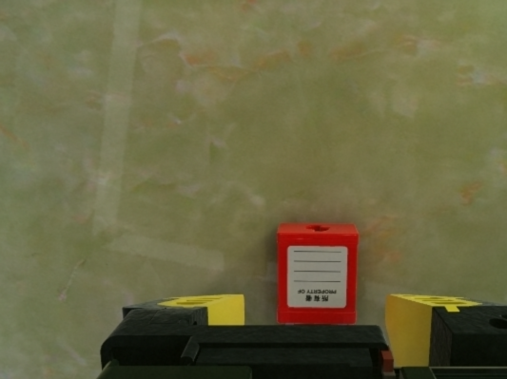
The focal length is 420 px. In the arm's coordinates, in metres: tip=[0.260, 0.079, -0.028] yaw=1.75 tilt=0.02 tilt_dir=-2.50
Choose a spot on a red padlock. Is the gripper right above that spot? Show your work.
Red padlock: pixel (315, 292)
Where the gripper would land: (314, 299)
Gap right in the image ≈ 0.001 m
Gap up in the image ≈ 0.004 m
Image right, in the arm's axes = (cos(yaw), sin(yaw)) = (cos(1.75), sin(1.75)) = (-0.178, 0.984)
Image up, in the arm's axes = (-sin(yaw), cos(yaw)) = (-0.984, -0.178)
Move = gap right × image right + gap up × image up = 0.001 × (-0.178, 0.984) + 0.004 × (-0.984, -0.178) = (-0.004, 0.000) m
New position = tip + move = (0.260, 0.079) + (-0.004, 0.000) = (0.256, 0.079) m
Distance to move = √((-0.004)² + 0.000²) = 0.004 m
Lined up (within 0.02 m)? 0.004 < 0.02, so yes
